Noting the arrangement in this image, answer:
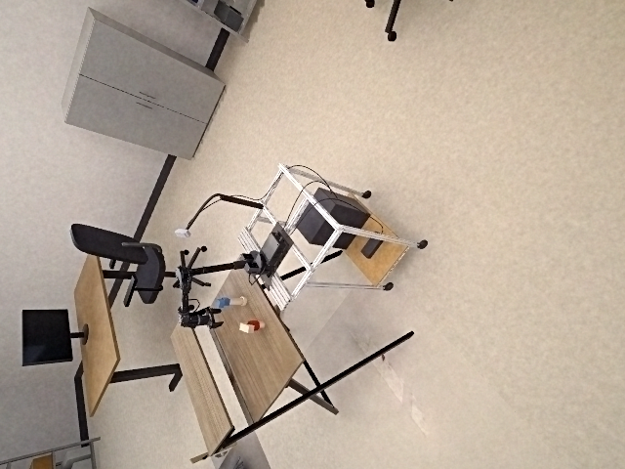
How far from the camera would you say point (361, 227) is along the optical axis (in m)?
1.92

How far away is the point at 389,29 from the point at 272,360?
6.412ft

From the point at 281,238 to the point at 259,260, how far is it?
0.13m

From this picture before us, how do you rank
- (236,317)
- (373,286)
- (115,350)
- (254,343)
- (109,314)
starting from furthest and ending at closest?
(109,314) → (115,350) → (373,286) → (236,317) → (254,343)

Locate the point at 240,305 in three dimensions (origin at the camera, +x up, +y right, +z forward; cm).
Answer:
(-33.7, -34.2, 166.9)

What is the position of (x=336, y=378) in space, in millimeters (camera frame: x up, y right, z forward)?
(-677, 112, 1648)

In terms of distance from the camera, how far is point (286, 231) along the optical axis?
5.145 ft

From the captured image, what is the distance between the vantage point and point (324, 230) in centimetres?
176.7

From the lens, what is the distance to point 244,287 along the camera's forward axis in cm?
169.2

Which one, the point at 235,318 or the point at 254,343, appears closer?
the point at 254,343

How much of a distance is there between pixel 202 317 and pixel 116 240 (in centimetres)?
180.6

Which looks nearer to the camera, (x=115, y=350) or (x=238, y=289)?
(x=238, y=289)

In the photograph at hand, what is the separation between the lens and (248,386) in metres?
1.57

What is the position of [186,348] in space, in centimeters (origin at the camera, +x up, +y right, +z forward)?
(-56.4, -62.7, 173.8)

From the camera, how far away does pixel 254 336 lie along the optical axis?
1591 millimetres

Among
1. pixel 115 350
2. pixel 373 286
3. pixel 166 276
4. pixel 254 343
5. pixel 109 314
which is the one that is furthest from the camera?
pixel 166 276

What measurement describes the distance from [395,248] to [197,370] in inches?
43.85

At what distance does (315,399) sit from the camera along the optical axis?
172.3 cm

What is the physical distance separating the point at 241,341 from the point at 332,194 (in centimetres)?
84.3

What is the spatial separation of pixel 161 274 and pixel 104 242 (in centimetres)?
49.8

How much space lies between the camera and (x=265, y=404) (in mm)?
1481

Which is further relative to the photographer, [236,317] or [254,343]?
[236,317]

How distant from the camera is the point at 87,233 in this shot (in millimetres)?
2777
